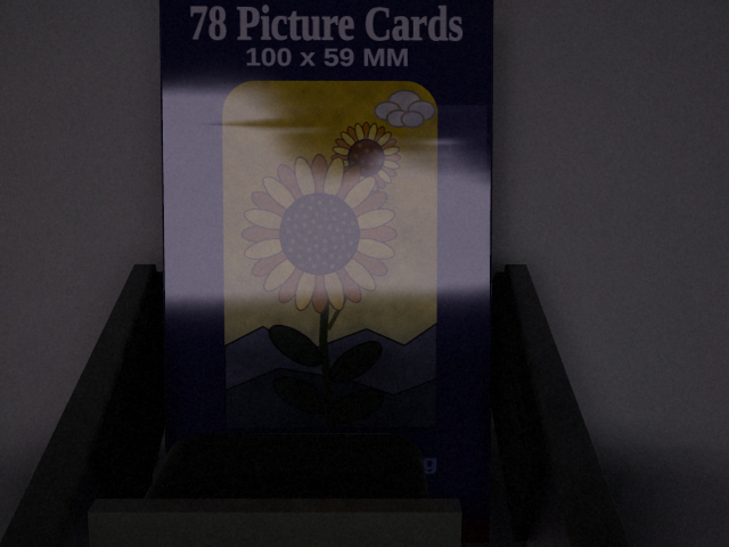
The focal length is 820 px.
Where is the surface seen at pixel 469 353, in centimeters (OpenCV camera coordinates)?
(1.9, 1.5, 14.9)

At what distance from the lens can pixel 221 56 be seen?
145 mm

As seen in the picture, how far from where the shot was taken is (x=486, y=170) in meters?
0.147

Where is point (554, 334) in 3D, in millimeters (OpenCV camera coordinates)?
(42, 14, 183)

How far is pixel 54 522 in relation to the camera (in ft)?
0.358

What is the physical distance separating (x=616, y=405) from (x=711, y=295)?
0.032 meters

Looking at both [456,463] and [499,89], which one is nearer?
[456,463]

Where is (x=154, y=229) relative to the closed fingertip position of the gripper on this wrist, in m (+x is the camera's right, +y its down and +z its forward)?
(-0.040, -0.019, 0.021)

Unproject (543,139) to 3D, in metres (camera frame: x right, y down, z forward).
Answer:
(0.040, -0.030, 0.184)

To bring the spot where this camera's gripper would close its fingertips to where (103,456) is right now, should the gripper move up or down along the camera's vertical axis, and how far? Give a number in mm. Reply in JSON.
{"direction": "down", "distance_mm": 18}

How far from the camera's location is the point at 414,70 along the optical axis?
14.6 centimetres

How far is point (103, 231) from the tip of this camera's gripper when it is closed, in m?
0.059

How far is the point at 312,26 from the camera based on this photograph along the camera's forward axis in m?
0.145

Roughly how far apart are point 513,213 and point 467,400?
0.052 meters

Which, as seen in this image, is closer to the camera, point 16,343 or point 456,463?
point 456,463

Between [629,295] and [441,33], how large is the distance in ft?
0.247

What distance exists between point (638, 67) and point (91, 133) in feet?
0.405

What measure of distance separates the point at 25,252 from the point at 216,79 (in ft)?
0.227

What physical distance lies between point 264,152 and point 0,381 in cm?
8.6

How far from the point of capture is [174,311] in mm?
147

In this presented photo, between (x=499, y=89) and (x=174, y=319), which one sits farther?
(x=499, y=89)

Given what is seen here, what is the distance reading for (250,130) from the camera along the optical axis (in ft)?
0.479

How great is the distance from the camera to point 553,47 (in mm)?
185

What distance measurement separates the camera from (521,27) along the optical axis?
0.606ft

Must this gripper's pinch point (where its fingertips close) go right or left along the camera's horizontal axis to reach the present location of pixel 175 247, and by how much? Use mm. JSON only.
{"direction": "left", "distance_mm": 27}
